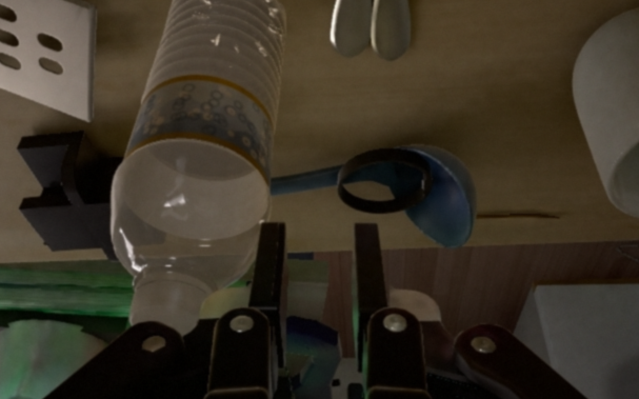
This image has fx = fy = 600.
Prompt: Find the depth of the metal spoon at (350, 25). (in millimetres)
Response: It's about 341 mm away.

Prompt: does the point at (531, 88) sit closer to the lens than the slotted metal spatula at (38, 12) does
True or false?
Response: False.

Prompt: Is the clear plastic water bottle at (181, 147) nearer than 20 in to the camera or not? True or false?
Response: True.

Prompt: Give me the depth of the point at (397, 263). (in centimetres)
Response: Maybe 212.0 cm.

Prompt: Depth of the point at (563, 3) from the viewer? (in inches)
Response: That's 13.1 in.

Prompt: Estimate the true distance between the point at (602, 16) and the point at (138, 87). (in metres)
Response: I get 0.281 m.

